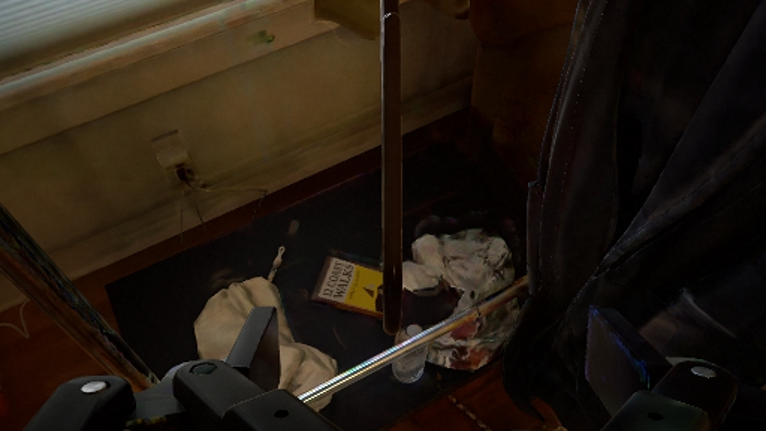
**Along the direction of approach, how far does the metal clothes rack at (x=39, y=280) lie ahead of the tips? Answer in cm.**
16.9 centimeters

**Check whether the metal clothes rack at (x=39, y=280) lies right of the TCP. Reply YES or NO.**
NO

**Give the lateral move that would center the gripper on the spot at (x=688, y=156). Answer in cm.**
Right by 24.3 centimeters

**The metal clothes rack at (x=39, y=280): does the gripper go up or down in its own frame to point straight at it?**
Down

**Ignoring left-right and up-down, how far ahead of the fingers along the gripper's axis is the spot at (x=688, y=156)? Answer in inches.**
13.2 inches

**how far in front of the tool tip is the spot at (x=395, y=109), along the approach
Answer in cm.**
3.3 centimeters

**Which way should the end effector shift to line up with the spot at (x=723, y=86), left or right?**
Right

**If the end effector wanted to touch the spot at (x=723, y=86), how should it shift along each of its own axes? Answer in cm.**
Right by 24.4 centimeters, up by 6.9 centimeters, forward by 29.7 centimeters

